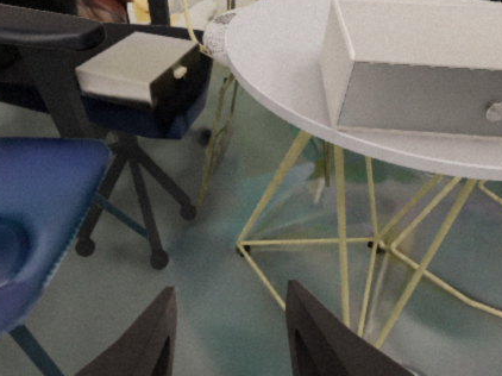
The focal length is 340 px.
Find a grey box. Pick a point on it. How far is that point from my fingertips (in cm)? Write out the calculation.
Where the fingertips would meet: pixel (230, 298), depth ≈ 11.1 cm
Grey box: pixel (140, 71), depth ≈ 73.6 cm
Ahead = object depth - fingertip depth = 73.6 - 11.1 = 62.5 cm
Right of the fingertips ≈ -19.6 cm
Down from the fingertips ≈ -28.2 cm
Straight-line distance = √(ahead² + right² + down²) = √(62.5² + (-19.6)² + (-28.2)²) = 71.3 cm
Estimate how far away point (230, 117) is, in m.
1.43
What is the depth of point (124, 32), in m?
1.04
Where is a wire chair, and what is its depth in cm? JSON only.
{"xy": [206, 163], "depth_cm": 98.1}
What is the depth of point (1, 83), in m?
0.82
